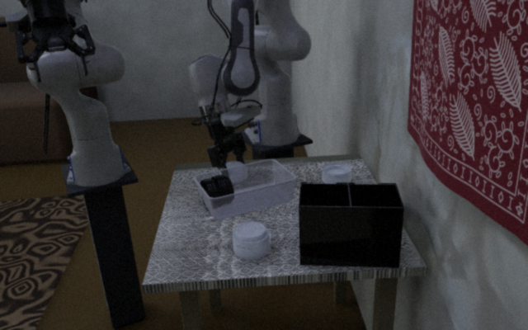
<question>Would you say the black organizer at pixel x=326, y=209 is wider than 10 inches?
a. Yes
b. No</question>
<answer>b</answer>
<question>What's the distance to the clear plastic box at pixel x=249, y=194 from the camera position?
a. 48 inches
b. 23 inches
c. 33 inches
d. 69 inches</question>
<answer>a</answer>
<question>How far into the scene is the black organizer at pixel x=326, y=209, counting from the camera?
a. 135 inches
b. 71 inches
c. 20 inches
d. 37 inches</question>
<answer>d</answer>
